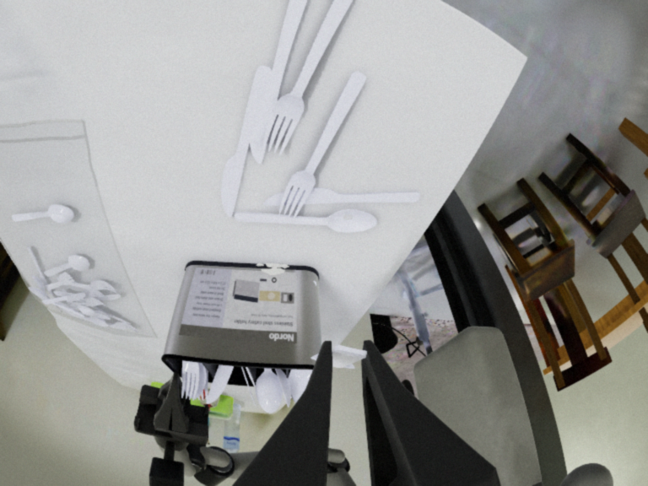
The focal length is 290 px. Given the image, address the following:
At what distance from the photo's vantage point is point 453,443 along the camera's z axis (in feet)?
0.171

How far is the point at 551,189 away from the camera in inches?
40.23

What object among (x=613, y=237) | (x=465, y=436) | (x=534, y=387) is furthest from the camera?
(x=613, y=237)

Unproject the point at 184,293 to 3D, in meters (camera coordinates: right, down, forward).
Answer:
(-0.164, 0.059, 0.307)

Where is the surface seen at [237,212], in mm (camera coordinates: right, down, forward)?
(-90, -32, 288)

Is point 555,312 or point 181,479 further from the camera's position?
point 555,312

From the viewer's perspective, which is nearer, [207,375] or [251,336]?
[251,336]

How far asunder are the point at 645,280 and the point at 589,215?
46.5cm

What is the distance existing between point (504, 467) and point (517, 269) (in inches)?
36.90

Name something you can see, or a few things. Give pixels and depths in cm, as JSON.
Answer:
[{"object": "white fork", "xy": [305, 177], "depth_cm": 25.8}, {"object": "clear plastic bag", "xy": [50, 251], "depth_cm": 29.7}, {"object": "white knife", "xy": [331, 194], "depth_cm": 27.7}, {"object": "chair", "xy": [547, 260], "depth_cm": 87.5}]

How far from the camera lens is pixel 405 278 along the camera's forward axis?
54.41 inches

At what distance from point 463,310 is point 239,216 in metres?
0.493

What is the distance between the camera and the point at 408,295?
1315 millimetres

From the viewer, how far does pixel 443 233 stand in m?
0.669

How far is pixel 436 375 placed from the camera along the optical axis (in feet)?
1.333

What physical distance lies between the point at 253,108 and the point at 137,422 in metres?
0.389

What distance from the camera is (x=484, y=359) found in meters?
0.338

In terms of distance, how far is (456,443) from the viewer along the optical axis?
0.052 metres
